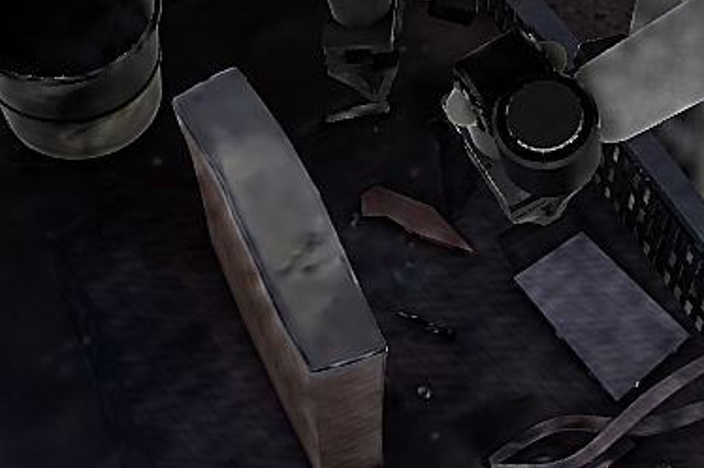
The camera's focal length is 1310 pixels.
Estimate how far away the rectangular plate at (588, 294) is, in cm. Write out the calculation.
True span ≈ 16.2 cm
Opposite edges: (549, 253), (653, 370)
Span in the image = √((653 - 549)² + (370 - 253)²) = 157 px
Depth = focal length · true span / span in the image = 1310 · 16.2 / 157 = 135.2 cm
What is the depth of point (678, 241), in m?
1.721
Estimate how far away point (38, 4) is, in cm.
141.3
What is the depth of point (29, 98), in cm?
129.5
